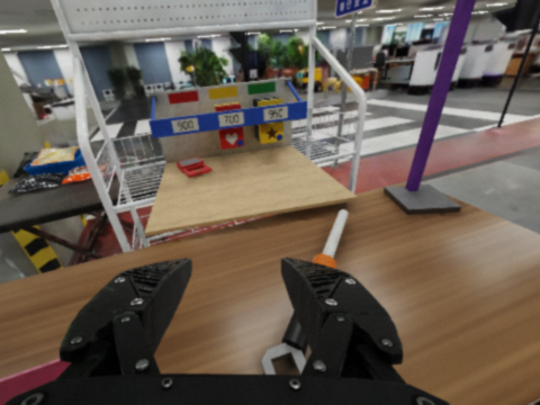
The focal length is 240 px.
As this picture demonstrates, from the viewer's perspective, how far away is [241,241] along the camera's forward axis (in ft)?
1.35

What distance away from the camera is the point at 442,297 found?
0.32 meters

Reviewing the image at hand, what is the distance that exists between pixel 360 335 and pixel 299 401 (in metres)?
0.05

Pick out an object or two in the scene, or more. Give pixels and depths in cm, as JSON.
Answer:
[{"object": "rack", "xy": [80, 78], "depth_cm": 50.5}, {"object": "orange packet", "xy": [83, 174], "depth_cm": 110.0}, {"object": "folding table", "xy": [34, 210], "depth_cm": 86.5}, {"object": "black packet", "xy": [44, 180], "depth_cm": 104.3}, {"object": "stand", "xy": [438, 204], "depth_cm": 48.1}]

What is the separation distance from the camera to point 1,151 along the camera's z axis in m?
1.18

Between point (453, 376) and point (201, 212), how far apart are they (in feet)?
1.28

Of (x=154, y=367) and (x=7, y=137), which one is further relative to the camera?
(x=7, y=137)

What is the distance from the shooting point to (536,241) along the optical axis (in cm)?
40.8

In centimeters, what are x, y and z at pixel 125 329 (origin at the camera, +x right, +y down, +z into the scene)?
(-4.9, 4.3, 7.5)

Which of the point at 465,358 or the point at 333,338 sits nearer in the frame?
the point at 333,338

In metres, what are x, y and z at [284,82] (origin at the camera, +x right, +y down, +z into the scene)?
(0.031, -0.340, 0.695)

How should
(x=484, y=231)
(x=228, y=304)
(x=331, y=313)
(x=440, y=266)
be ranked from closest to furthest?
(x=331, y=313), (x=228, y=304), (x=440, y=266), (x=484, y=231)

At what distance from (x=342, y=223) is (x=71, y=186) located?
4.193 feet

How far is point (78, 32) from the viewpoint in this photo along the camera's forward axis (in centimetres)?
52.4

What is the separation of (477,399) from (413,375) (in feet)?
0.15

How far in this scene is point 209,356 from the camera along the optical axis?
0.25 meters

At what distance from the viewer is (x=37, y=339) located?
0.25 metres

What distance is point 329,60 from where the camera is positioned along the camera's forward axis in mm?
754
